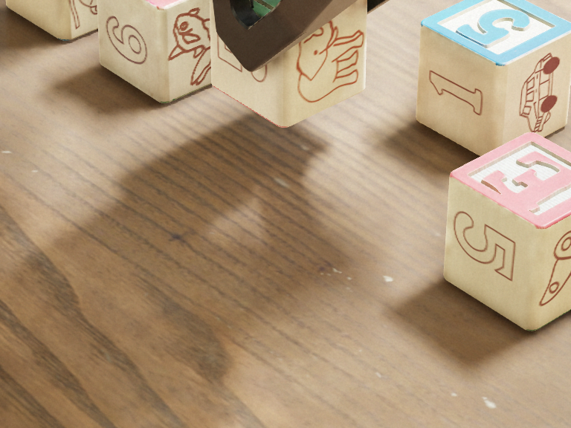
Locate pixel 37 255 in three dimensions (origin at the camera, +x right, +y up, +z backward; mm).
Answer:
(-61, -10, -525)

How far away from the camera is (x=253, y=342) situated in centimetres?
49.8

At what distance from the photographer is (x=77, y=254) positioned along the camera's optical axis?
526 mm

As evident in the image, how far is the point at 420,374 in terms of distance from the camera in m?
0.488

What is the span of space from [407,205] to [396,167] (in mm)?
17

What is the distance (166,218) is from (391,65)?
0.315ft

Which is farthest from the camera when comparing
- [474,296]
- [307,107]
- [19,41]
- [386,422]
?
[19,41]

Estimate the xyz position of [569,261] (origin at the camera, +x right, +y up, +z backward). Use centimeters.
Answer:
(6.6, -1.1, -49.7)

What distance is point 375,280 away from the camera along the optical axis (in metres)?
0.518

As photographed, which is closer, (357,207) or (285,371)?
(285,371)

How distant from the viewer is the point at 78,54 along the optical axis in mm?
604

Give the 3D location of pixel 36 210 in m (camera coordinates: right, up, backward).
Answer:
(-0.063, 0.001, -0.541)

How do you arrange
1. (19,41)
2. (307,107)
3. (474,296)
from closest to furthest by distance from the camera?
1. (474,296)
2. (307,107)
3. (19,41)

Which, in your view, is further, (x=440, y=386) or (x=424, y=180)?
(x=424, y=180)

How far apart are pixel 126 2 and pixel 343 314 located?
12.0cm

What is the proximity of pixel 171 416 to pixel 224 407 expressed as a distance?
0.040 feet

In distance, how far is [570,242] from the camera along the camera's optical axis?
0.494 meters

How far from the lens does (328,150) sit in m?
0.565

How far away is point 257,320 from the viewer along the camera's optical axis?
0.505 m

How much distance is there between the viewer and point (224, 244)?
1.737 feet

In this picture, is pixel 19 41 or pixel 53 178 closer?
pixel 53 178

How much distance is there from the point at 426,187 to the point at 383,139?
2.5 centimetres

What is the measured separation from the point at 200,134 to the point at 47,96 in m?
0.046
